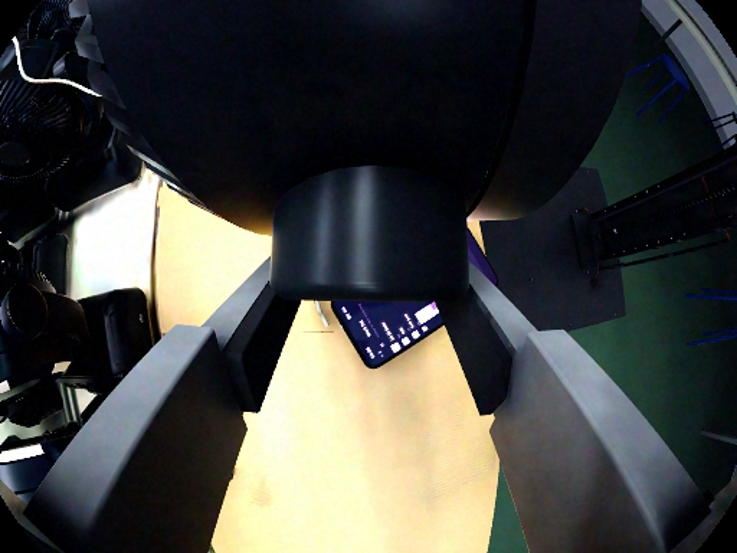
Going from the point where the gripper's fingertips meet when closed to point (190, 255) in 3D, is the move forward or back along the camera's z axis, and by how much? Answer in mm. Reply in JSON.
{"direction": "forward", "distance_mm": 215}

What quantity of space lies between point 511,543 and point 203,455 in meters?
1.762

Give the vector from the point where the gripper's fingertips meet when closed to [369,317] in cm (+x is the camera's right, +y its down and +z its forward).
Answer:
(0.1, 3.8, 18.4)

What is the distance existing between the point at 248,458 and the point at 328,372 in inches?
5.75

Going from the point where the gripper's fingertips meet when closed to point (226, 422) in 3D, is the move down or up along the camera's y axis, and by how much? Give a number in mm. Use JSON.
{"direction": "down", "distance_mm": 22}

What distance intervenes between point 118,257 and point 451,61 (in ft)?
1.422

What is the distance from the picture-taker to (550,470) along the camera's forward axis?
2.4 centimetres

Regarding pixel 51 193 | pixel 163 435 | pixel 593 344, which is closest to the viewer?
pixel 163 435

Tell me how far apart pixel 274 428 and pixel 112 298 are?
22.4 cm

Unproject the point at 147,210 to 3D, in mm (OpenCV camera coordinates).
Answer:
(-286, -85, 301)

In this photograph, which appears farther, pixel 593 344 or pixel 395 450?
pixel 593 344

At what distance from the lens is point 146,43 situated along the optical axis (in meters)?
0.021

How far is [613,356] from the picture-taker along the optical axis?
3.429 feet

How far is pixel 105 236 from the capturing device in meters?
0.296

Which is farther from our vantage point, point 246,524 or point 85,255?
point 85,255

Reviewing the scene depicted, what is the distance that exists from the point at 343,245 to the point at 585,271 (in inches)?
36.35

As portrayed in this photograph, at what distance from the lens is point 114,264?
29.2 cm

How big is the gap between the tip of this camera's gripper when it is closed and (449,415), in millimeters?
266

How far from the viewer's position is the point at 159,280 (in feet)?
0.955

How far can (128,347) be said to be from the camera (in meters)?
0.231

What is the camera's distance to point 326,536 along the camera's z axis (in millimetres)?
260

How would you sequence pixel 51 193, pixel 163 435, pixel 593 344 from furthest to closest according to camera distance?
pixel 593 344, pixel 51 193, pixel 163 435

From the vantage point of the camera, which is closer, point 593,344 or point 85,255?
point 85,255

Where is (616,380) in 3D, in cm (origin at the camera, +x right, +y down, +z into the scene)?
(122.9, 51.6, 103.1)

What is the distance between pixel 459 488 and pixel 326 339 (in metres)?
0.239

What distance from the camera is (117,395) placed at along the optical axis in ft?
0.069

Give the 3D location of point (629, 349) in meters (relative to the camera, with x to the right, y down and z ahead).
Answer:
(1.325, 0.369, 1.050)
